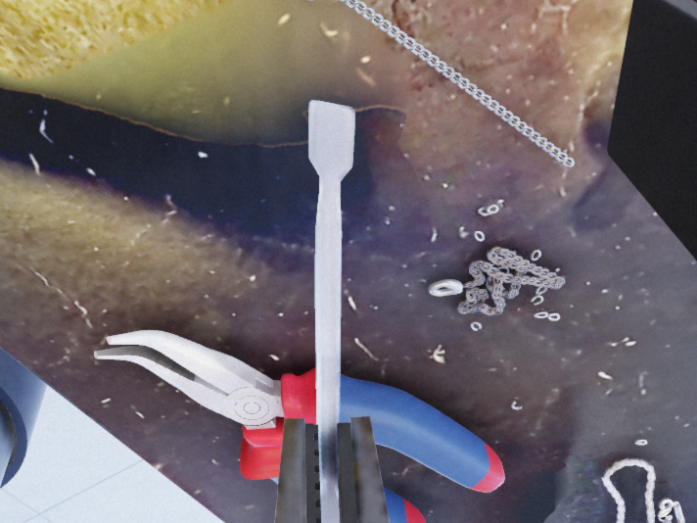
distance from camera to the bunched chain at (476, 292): 11.1 inches.
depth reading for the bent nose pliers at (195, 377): 11.1 inches.
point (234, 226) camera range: 10.4 inches.
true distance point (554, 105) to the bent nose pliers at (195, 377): 5.7 inches.
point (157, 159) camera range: 9.7 inches.
